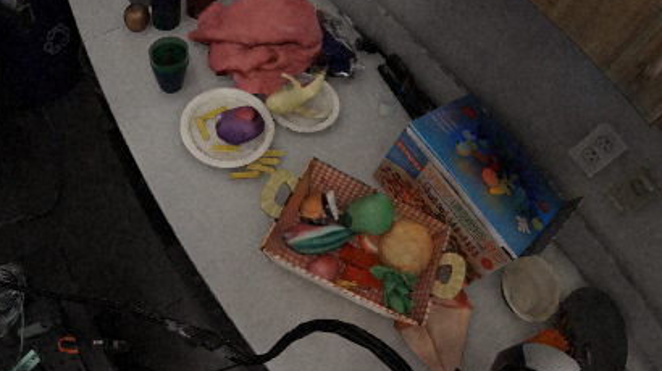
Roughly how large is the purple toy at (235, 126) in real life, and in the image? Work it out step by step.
Actual size ≈ 8.8 cm
Endpoints: (216, 132), (263, 118)
Apparent size = √((263 − 216)² + (132 − 118)²) = 49 px
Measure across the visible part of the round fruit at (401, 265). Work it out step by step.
Actual size ≈ 6.8 cm
Endpoints: (379, 258), (420, 272)
Apparent size = √((420 − 379)² + (272 − 258)²) = 43 px
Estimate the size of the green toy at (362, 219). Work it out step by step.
Actual size ≈ 8.1 cm
Endpoints: (344, 227), (392, 207)
Apparent size = √((392 − 344)² + (227 − 207)²) = 52 px
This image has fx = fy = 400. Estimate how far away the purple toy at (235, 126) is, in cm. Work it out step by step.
Depth = focal length × actual size / apparent size = 400 × 8.8 / 49 = 71.8 cm
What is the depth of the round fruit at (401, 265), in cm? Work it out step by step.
Depth = focal length × actual size / apparent size = 400 × 6.8 / 43 = 63.3 cm
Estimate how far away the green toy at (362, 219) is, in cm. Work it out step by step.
Depth = focal length × actual size / apparent size = 400 × 8.1 / 52 = 62.3 cm
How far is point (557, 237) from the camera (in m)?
0.800
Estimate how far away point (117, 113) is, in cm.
68.1
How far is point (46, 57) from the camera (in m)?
1.324
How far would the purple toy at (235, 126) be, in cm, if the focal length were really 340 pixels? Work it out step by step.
Depth = focal length × actual size / apparent size = 340 × 8.8 / 49 = 61.1 cm
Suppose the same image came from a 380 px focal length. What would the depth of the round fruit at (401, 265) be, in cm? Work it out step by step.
Depth = focal length × actual size / apparent size = 380 × 6.8 / 43 = 60.1 cm
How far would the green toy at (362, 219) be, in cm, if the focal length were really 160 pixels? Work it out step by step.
Depth = focal length × actual size / apparent size = 160 × 8.1 / 52 = 24.9 cm
